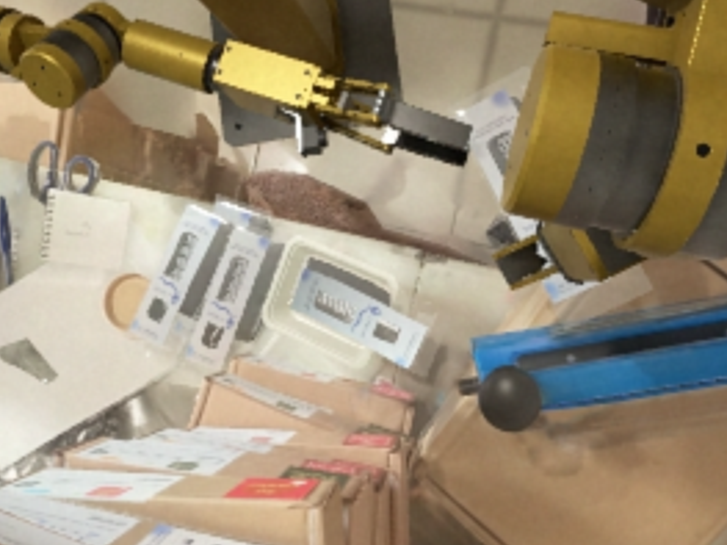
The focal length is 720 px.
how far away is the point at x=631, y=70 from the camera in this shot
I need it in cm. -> 24cm
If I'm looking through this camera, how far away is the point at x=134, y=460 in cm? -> 53cm
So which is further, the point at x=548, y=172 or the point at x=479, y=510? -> the point at x=479, y=510
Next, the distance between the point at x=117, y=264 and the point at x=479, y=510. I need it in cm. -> 57cm
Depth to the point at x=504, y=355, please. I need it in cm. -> 68cm
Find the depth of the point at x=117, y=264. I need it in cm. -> 98cm
